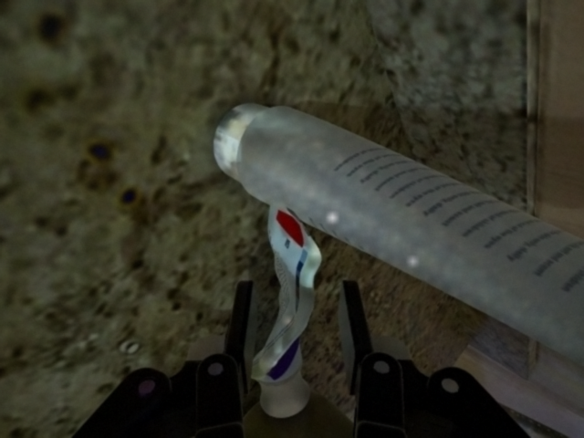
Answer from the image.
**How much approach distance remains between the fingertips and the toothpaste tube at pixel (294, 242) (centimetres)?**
1.4

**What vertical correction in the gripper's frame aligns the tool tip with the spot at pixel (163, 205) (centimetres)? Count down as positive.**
-3.1

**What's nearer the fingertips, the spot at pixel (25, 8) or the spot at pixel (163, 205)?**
spot at pixel (163, 205)

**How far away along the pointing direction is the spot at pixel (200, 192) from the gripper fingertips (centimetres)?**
3.2

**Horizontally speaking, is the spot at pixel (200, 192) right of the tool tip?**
no

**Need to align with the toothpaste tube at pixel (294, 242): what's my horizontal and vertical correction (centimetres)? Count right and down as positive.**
(-0.1, -1.8)

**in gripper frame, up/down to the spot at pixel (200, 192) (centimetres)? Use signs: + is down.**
-3.2

